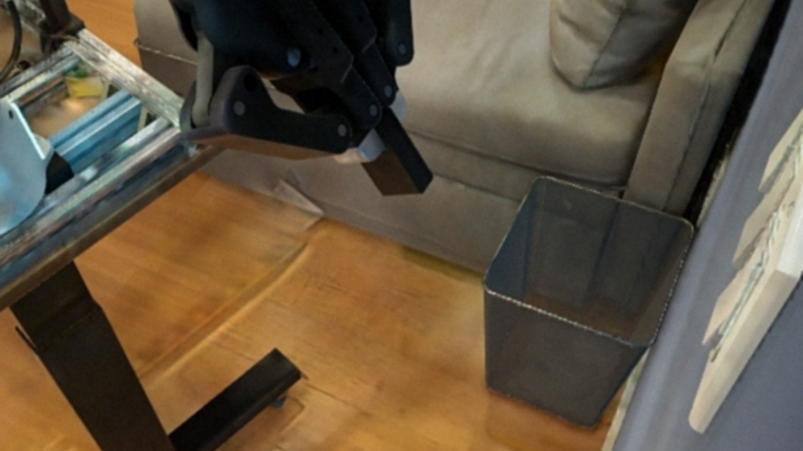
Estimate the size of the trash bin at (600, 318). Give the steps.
True span: about 40.3 cm
Edge pixels: (533, 409), (610, 195)
Span in pixels = sqrt((610 - 533)^2 + (409 - 195)^2) = 227 px
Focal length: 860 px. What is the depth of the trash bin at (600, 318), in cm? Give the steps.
Distance = focal length * true span / span in pixels = 860 * 40.3 / 227 = 152.7 cm
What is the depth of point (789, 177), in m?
0.321
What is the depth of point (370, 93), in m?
0.320
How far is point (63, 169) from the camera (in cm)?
94.2
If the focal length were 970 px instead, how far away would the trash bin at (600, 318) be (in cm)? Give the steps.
Distance = focal length * true span / span in pixels = 970 * 40.3 / 227 = 172.2 cm
